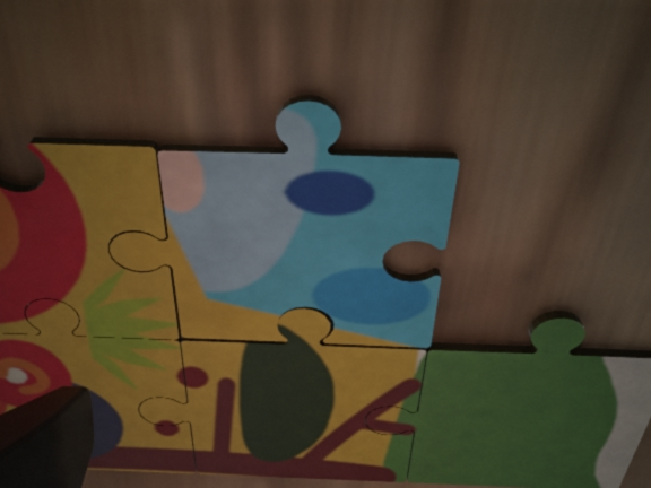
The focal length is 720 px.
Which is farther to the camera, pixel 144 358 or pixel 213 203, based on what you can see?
pixel 144 358

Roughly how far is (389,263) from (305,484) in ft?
0.27

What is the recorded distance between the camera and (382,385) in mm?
177

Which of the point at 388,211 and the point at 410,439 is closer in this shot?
the point at 388,211

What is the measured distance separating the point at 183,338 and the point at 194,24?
0.246ft

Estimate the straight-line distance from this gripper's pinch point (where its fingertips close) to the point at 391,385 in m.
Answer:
0.07

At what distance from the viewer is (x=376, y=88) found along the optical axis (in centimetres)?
13.4

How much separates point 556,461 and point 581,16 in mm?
120

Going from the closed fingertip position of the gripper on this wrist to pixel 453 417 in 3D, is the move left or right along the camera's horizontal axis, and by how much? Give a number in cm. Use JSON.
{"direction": "right", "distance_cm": 2.4}

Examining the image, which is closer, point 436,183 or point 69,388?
point 69,388

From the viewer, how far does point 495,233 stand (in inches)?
6.05

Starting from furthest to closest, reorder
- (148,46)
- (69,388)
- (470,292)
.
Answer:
(470,292)
(148,46)
(69,388)

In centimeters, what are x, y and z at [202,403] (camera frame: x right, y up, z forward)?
(-3.1, -4.0, 18.1)

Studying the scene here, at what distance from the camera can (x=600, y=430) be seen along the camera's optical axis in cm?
18.7

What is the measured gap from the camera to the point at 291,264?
15.4 cm

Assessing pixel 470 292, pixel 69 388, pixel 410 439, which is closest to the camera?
pixel 69 388

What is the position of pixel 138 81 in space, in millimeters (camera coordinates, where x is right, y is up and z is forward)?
(-35, 30, 133)

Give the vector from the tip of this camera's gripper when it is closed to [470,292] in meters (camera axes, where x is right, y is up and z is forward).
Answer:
(0.024, 0.017, 0.052)

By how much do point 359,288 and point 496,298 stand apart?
3.2 centimetres

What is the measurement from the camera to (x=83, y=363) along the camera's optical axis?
172mm

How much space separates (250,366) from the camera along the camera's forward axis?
173 millimetres

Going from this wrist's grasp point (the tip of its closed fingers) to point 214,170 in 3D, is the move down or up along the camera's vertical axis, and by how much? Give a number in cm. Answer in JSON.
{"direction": "up", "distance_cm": 4.2}

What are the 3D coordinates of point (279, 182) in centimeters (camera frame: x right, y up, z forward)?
(-0.9, 1.2, 14.2)

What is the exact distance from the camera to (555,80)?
13.3 cm

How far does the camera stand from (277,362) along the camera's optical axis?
172 millimetres

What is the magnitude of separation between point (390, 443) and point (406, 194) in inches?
3.05
